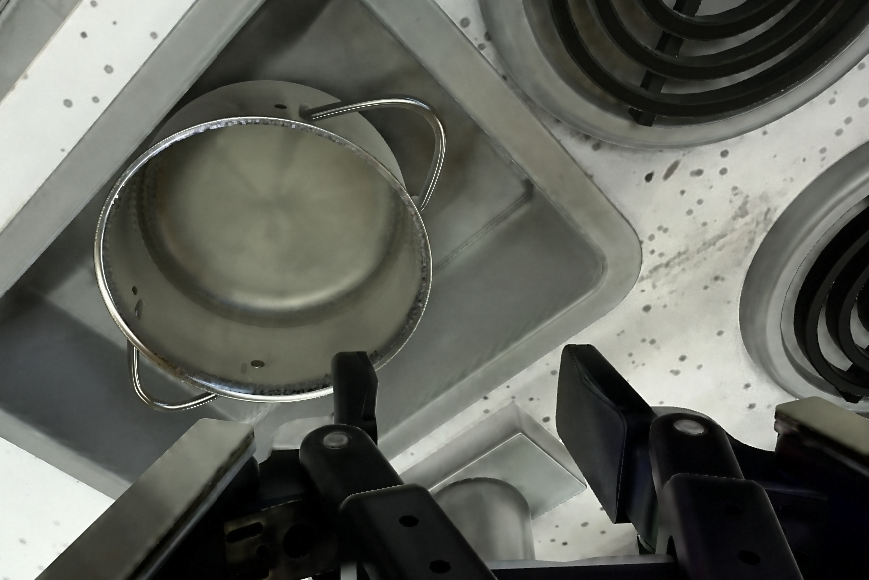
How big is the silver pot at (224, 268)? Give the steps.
True size: about 12.9 cm
Opposite edges: (94, 232), (432, 268)
Apparent size = sqrt((432 - 94)^2 + (268 - 232)^2) = 340 px
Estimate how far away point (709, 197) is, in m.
0.27
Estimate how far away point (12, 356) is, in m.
0.34
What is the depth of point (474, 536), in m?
0.30
